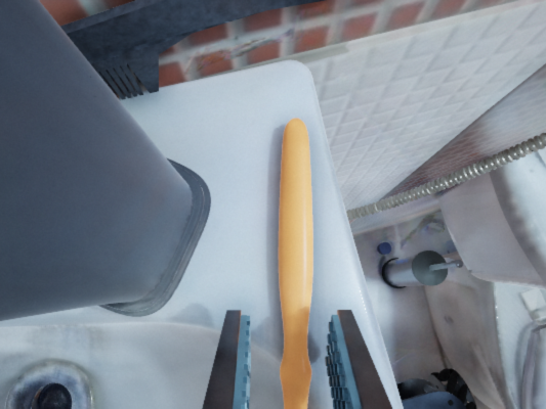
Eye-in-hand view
Of the grey cylinder seen at <408, 266> and the flexible ribbed hose seen at <504, 155>, the camera is farther from the grey cylinder.
The estimated distance from the spot at pixel <271, 43> to the grey cylinder seen at <408, 266> is 976 mm.
The estimated depth of the spot at pixel <267, 241> from the camera is 152 mm.
Between the spot at pixel <423, 236> and the spot at pixel <271, 43>, the more distant from the lens is the spot at pixel <423, 236>.
The distance of the spot at pixel <413, 231> from the flexible ribbed hose seen at <504, 155> is about 949 mm.
The spot at pixel <243, 211> is at a depth of 153 mm.
Measured from the camera, the spot at pixel <417, 367> is 1178 mm away.
In camera coordinates, the spot at pixel <165, 270> has a depth of 139 mm.
